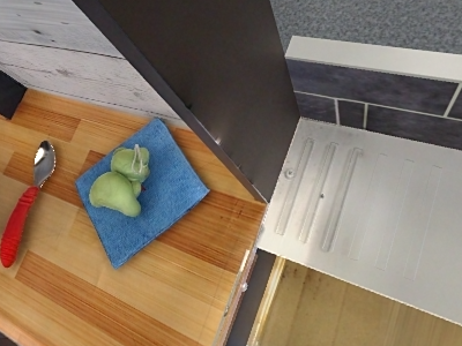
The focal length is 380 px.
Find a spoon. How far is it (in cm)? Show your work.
Pixel: (8, 241)
Edges: (2, 264), (52, 145)
Span in pixels = √((52 - 2)² + (264 - 145)²) = 129 px
Real span ≈ 13.4 cm
Distance = focal length × real span / span in pixels = 380 × 13.4 / 129 = 39.5 cm
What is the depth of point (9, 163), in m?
0.454
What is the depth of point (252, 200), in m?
0.333
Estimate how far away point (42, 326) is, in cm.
36.5
